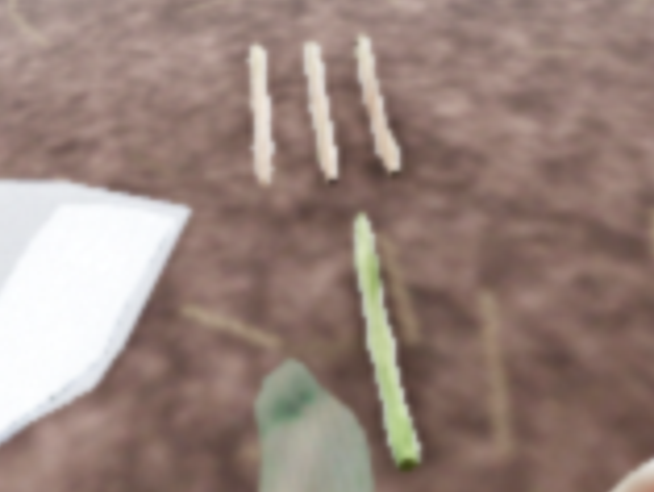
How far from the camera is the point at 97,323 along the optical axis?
0.235m

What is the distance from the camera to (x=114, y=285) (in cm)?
24.5

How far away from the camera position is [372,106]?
0.998 ft

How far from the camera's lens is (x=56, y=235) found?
0.856 ft

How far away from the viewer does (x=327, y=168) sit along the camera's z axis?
0.281 metres

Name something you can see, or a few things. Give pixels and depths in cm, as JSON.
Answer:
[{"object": "long green stem", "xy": [376, 339], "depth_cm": 22.9}]

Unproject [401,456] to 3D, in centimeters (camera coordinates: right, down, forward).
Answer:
(1.4, 4.8, 20.6)

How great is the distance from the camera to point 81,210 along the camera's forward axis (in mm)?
269

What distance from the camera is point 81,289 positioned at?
9.60 inches

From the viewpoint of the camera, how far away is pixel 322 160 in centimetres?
28.4
